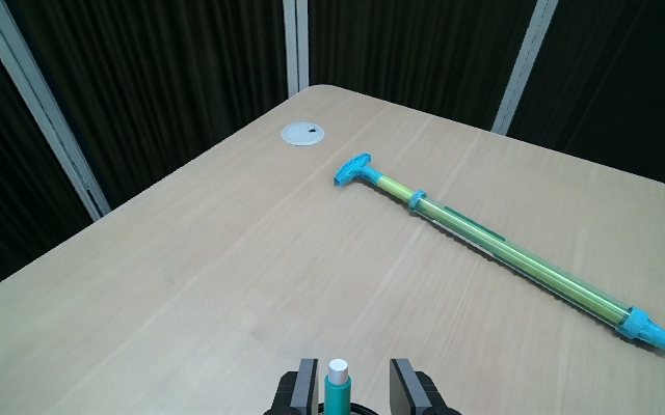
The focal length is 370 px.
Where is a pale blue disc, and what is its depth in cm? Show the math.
Location: (315, 133)
Opposite edges: (282, 134), (323, 134)
Span in the image = 323 - 282 = 41 px
True span ≈ 7.0 cm
Depth = focal length · true span / span in the image = 370 · 7.0 / 41 = 63.2 cm
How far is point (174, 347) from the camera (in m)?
0.362
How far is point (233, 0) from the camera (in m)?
0.700
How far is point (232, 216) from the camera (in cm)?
49.6
